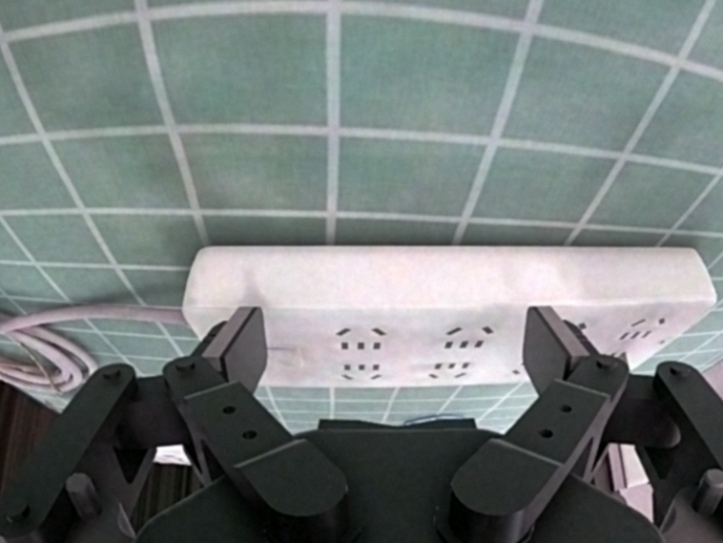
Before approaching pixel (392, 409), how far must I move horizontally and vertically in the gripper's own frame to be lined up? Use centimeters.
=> left 0.1 centimeters, then down 16.7 centimeters
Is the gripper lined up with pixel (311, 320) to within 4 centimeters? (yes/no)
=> yes
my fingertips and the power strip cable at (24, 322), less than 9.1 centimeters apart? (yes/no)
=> no
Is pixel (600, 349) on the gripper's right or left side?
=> right
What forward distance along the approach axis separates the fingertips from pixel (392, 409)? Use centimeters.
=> 18.8 centimeters
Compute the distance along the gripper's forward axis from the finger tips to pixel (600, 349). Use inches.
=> 1.7 inches
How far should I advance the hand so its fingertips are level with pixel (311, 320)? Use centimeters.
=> 0.9 centimeters
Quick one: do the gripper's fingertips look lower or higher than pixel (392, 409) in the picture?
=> higher
